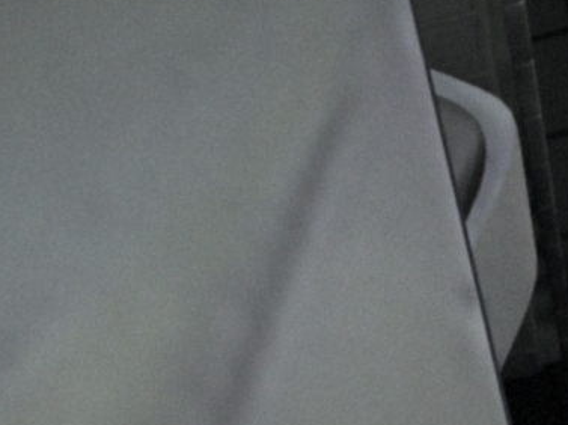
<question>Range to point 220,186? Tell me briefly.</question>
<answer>Maybe 78.3 centimeters.</answer>
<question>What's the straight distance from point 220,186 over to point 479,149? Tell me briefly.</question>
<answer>Close to 11.7 centimeters.</answer>
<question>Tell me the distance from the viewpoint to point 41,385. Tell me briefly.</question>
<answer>Somewhere near 77.7 centimeters.</answer>
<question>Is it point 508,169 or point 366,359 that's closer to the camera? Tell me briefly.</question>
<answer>Going with point 366,359.</answer>
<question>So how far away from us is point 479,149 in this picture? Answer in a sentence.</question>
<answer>That's 88.0 centimeters.</answer>
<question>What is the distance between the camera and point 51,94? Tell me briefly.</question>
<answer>79.1 centimeters.</answer>
